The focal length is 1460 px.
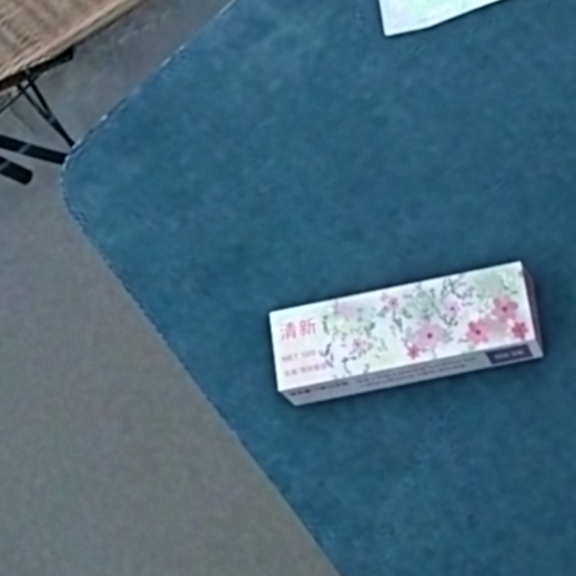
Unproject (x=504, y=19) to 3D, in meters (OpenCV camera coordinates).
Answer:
(0.178, -0.219, 1.182)

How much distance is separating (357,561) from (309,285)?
0.217m

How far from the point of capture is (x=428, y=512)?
108.9 cm

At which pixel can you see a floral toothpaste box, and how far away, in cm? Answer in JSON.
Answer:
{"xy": [311, 339], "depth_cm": 112.2}

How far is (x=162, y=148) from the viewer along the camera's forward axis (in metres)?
1.256

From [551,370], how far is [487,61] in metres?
0.260

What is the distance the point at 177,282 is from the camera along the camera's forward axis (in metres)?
1.213

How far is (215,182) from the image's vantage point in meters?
1.228

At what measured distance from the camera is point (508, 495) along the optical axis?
107.3cm

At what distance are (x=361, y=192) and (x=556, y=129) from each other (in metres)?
0.163

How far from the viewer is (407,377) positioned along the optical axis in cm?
111.2

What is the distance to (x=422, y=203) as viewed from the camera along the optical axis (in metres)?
1.160

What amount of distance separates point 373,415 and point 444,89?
27.1 centimetres

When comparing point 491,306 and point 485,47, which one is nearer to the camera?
point 491,306

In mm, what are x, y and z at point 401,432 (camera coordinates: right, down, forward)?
(85, 107, 1113)

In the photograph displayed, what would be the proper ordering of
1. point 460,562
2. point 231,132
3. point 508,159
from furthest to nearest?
point 231,132 → point 508,159 → point 460,562

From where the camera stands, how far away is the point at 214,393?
1173 mm

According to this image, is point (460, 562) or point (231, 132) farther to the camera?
point (231, 132)
